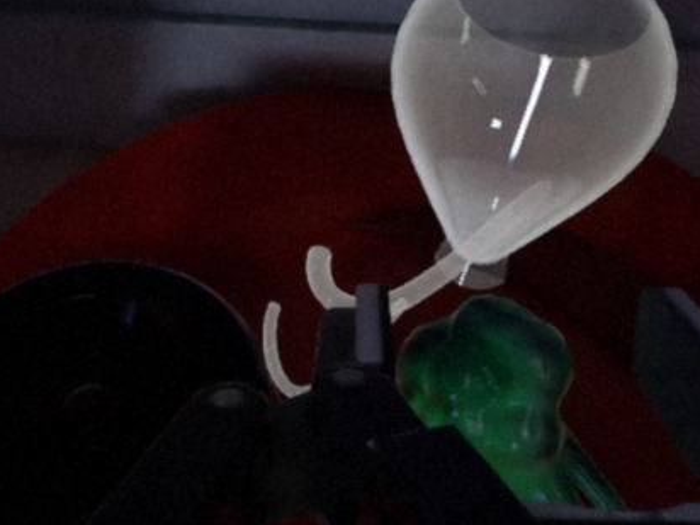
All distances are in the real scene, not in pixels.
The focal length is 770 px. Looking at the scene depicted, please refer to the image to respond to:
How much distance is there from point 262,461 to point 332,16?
149 millimetres

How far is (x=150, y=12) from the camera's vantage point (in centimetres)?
22.0

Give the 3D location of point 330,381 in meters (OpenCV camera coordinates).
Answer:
(-0.003, 0.018, 0.118)

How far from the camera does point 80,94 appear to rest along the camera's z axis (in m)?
0.24

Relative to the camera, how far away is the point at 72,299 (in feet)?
0.53

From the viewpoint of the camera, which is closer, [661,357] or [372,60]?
[661,357]

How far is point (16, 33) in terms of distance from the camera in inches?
8.72

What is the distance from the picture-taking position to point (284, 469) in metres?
0.11

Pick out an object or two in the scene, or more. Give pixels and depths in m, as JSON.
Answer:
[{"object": "translucent vessel", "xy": [502, 118], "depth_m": 0.151}]

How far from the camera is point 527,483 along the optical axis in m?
0.16

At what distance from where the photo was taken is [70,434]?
0.490 feet

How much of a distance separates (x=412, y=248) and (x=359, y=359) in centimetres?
10.6

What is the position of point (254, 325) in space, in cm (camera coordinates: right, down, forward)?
(-2.7, 1.7, 21.3)

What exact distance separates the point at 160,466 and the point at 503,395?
3.05 inches

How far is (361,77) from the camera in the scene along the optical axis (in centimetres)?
23.2

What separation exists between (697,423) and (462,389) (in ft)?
0.14

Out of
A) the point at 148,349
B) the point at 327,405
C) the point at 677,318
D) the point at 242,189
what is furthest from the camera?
the point at 242,189

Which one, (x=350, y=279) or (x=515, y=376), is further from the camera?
(x=350, y=279)
